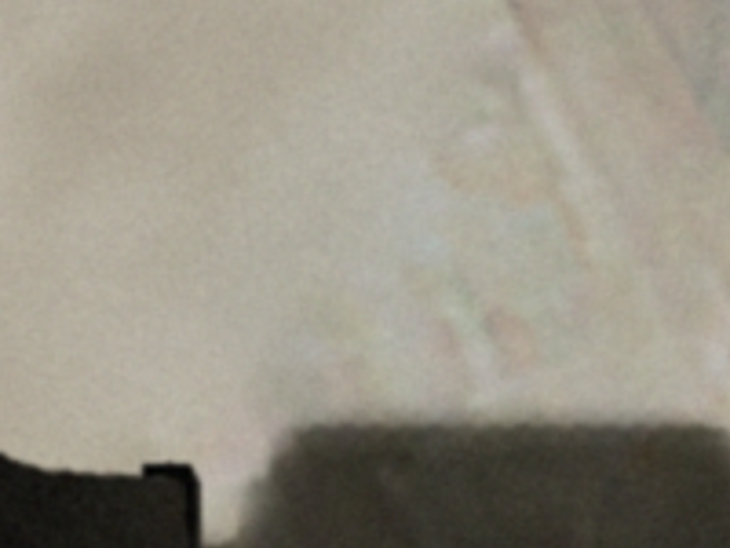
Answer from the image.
What's the distance between point (x=67, y=432) and point (x=571, y=513) in centimetres?
4.5 cm
Checking: how far is point (x=520, y=231) from my camera right now in centimetres?
14.5 cm
Point (x=235, y=96) vs point (x=684, y=516), which is nearer the lens?
Point (x=684, y=516)
Say the depth of point (x=447, y=458). Answer in centimetres.
13.4 cm
At what distance from the camera does point (x=571, y=513) appear in centimetres?
13.0 cm
How far does the camera sit from point (x=67, y=432) in centimetres?
13.7 cm
How far is point (x=728, y=93) to point (x=235, y=96) in centimetres?
5.0 cm
